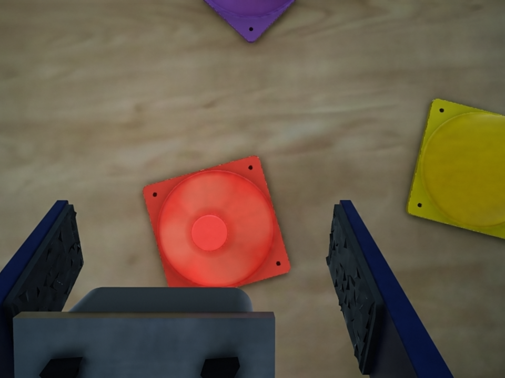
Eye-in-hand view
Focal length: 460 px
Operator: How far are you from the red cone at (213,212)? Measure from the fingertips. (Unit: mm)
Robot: About 159 mm
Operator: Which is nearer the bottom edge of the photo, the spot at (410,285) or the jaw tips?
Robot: The spot at (410,285)
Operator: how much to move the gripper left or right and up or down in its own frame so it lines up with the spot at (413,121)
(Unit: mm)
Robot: Right 207 mm / down 76 mm
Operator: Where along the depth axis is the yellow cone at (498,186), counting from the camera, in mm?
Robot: About 404 mm
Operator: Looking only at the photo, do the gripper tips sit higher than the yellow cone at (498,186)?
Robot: No
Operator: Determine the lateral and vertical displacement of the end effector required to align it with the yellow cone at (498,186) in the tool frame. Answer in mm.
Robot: Right 245 mm / down 95 mm
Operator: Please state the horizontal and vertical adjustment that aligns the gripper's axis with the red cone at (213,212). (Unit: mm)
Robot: Left 2 mm / down 73 mm
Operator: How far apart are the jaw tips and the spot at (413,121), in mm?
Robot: About 404 mm
